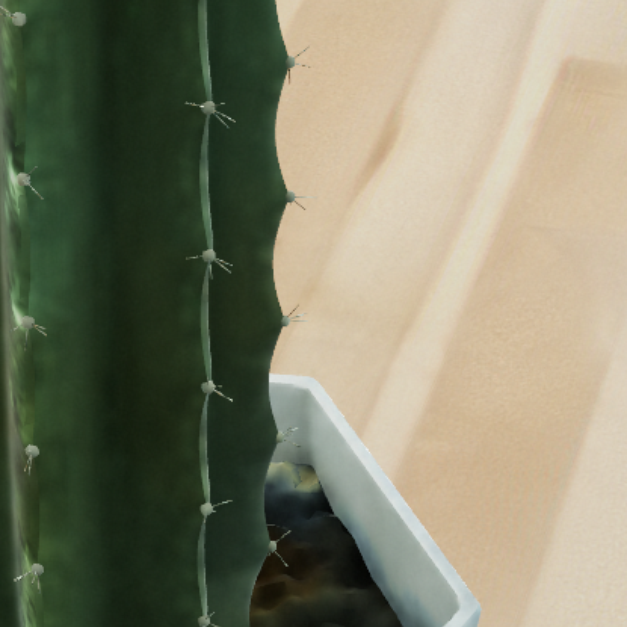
Of the pair the green cactus at column 26, row 117 and the point at column 511, row 508, the one farther out is the point at column 511, row 508.
The point at column 485, row 83 is at a depth of 91.3 cm.
Of the point at column 437, row 537 and the point at column 68, row 561, the shallower in depth is the point at column 68, row 561.
In this photo, of the point at column 168, row 33 and the point at column 301, row 626, the more distant one is the point at column 301, row 626.
The point at column 322, row 41 appears at a camera distance of 92.9 cm.
The distance of the green cactus at column 26, row 117 from the point at column 437, row 537 is about 33.5 cm.
